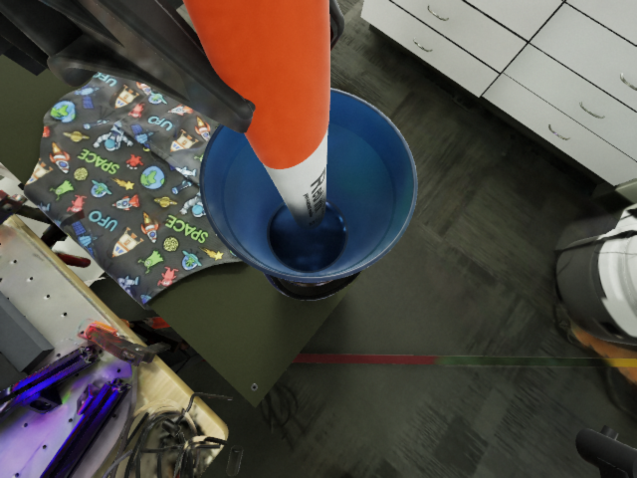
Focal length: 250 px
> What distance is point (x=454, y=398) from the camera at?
about 107.0 cm
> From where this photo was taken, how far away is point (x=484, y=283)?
about 119.1 cm
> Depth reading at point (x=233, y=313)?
about 37.6 cm
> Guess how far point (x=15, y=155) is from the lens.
about 41.4 cm
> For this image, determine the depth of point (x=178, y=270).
about 38.2 cm
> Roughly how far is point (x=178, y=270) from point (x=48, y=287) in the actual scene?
about 20.2 cm
